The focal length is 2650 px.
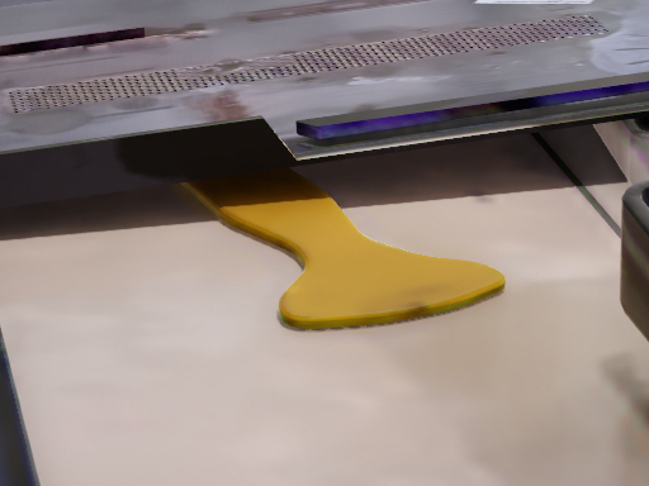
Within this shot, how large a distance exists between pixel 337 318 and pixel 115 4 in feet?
0.816

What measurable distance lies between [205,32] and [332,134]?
0.391 feet

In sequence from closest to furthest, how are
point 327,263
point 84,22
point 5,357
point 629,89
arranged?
point 5,357 < point 327,263 < point 629,89 < point 84,22

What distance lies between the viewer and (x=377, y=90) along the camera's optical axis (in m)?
0.681

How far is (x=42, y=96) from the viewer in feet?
2.294

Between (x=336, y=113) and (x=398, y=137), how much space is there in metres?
0.028

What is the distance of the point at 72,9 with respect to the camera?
0.784m

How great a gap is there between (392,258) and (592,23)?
158 millimetres

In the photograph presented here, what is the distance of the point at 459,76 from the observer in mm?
688

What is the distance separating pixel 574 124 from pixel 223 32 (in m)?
0.141

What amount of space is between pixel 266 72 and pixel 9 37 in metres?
0.094

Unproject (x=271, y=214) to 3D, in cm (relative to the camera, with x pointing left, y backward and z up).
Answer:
(1.2, -62.2, 0.7)

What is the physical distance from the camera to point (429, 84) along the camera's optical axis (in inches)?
26.90

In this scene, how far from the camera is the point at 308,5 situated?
767 mm

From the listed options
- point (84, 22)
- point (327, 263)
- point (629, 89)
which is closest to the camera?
point (327, 263)

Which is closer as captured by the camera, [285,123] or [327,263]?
[327,263]

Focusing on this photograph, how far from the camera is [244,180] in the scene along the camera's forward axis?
2.120 feet

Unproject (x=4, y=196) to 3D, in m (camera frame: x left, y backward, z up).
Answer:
(0.074, -0.616, 0.011)

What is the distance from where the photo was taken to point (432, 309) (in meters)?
0.568

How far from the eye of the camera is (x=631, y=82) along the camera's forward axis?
2.139ft

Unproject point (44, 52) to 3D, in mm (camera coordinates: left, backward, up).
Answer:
(78, -741, 53)

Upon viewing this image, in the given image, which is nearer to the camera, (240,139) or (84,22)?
(240,139)
